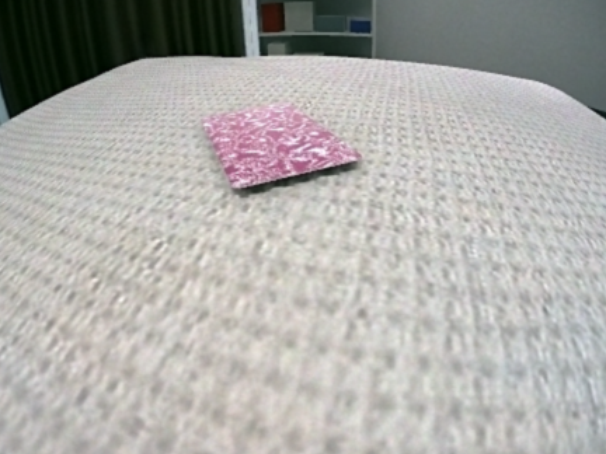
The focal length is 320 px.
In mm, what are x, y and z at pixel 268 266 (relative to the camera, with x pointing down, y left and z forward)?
(11, 9, 89)

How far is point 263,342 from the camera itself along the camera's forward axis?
0.070 m

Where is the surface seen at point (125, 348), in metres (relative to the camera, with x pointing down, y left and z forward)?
(0.031, 0.042, 0.066)

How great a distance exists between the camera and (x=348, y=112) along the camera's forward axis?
187 millimetres

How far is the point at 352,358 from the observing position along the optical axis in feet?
0.218

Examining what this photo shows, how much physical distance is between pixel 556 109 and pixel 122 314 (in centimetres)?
33.1

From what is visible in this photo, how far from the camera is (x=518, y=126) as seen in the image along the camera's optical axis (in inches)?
6.74

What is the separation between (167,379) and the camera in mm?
61

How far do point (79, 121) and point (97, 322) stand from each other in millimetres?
210

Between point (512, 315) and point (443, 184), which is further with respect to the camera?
point (443, 184)

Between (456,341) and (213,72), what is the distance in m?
0.321

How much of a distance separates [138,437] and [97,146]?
6.62 inches

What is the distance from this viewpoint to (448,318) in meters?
0.072

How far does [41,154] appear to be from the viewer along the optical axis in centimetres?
15.4

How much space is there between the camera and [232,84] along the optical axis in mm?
246

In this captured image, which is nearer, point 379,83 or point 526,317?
point 526,317

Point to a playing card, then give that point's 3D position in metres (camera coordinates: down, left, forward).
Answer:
[261, 149], at (-0.034, 0.018, 0.137)

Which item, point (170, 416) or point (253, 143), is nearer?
point (170, 416)
